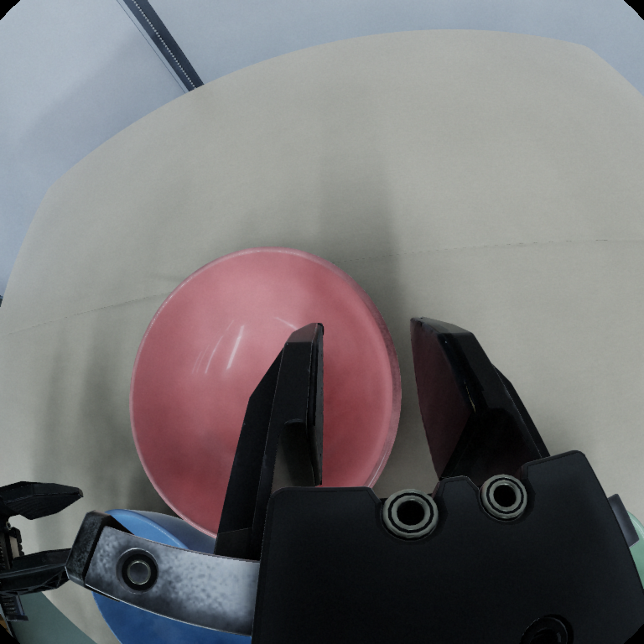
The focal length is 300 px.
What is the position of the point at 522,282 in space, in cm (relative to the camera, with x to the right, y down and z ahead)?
(12.0, -2.4, 15.4)

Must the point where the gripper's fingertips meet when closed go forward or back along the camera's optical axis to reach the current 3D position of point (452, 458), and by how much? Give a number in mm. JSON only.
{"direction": "back", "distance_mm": 45}

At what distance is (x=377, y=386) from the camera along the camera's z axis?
134 millimetres

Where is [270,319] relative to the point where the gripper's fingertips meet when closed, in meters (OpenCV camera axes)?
(-0.044, -0.006, 0.070)

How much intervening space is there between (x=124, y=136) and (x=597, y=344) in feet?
2.274

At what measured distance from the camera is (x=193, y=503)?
4.59 inches

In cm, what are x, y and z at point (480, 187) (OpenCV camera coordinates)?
(11.2, -9.5, 18.1)

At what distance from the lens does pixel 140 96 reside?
465 mm

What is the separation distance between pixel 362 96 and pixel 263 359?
10.59 inches

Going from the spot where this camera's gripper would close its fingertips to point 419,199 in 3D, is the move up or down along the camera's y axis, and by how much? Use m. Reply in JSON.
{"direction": "up", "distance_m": 0.088}

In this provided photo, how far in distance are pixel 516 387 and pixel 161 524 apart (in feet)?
0.635

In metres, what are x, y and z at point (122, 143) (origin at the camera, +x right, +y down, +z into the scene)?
(-0.354, -0.315, 0.392)

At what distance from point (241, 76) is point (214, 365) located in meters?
0.432

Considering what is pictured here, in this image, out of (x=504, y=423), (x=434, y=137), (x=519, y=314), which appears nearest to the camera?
(x=504, y=423)

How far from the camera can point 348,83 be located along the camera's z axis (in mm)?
262

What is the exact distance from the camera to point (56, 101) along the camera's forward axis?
37.4 cm

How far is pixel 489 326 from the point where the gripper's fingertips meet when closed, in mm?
93

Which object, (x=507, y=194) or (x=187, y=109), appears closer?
(x=507, y=194)

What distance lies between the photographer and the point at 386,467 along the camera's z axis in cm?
14.5

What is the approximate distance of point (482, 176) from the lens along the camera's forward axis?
18.3cm

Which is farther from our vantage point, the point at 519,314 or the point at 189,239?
the point at 189,239

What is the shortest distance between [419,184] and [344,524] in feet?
0.713

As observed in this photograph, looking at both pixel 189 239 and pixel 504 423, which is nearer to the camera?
pixel 504 423

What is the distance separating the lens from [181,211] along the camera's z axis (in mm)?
255

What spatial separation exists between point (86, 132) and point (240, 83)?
0.512 metres

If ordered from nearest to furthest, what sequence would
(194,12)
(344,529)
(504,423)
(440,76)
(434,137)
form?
(344,529) < (504,423) < (434,137) < (440,76) < (194,12)

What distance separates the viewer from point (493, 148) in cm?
18.8
